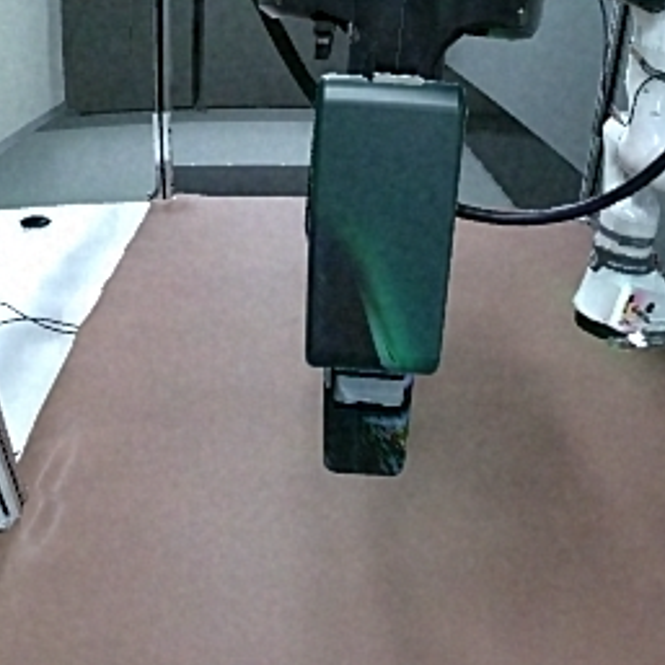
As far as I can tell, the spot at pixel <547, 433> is 39.6 inches from the camera.
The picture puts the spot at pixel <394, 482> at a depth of 35.5 inches.
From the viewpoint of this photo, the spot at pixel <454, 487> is 35.2 inches away.
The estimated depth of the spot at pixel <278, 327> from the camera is 49.6 inches.
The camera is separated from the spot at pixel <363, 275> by 5.2 inches.
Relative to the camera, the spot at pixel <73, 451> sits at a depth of 37.0 inches.
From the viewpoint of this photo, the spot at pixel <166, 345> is 47.1 inches away.
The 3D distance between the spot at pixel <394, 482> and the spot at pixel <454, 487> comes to 3.1 inches.
